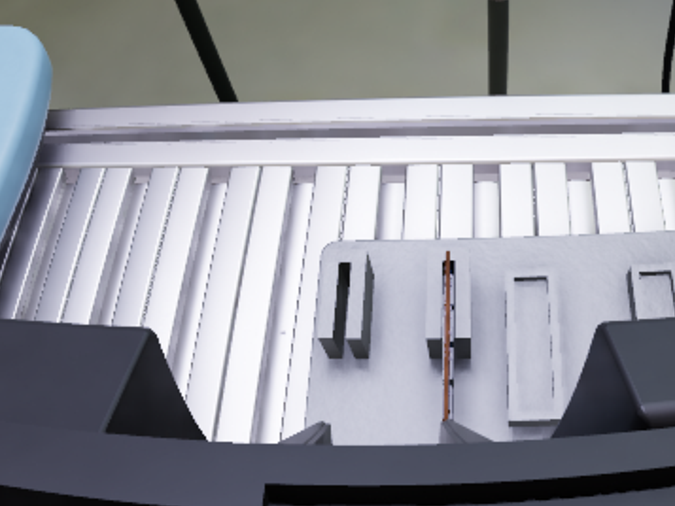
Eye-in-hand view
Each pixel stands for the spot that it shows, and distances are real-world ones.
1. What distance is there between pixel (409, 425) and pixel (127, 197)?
172 mm
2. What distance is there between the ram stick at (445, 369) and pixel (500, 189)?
100 mm
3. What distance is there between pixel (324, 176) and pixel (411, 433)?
121 mm
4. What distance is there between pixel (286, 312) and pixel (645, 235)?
147 mm
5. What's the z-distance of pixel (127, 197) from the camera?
335 mm
